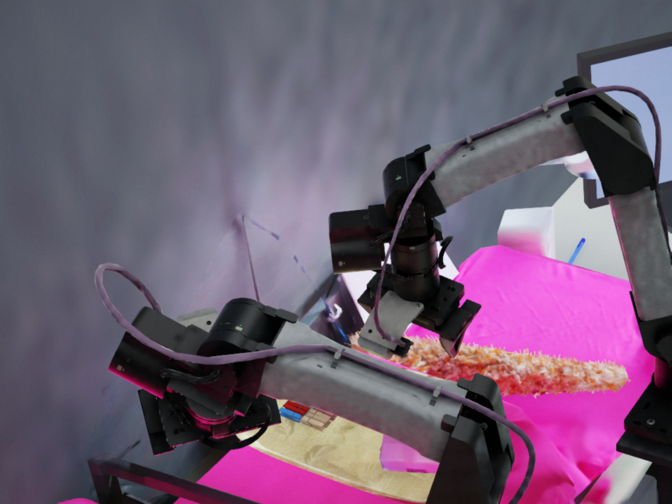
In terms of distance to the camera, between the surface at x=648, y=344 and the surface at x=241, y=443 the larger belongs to the surface at x=648, y=344.
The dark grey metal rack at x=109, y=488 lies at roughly 2.19 metres from the camera.
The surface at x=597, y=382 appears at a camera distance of 2.50 metres.
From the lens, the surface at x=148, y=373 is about 1.70 metres away.
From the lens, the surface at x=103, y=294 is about 1.61 metres away.
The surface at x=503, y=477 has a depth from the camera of 1.68 metres.
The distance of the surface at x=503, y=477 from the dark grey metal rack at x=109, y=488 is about 0.67 metres.
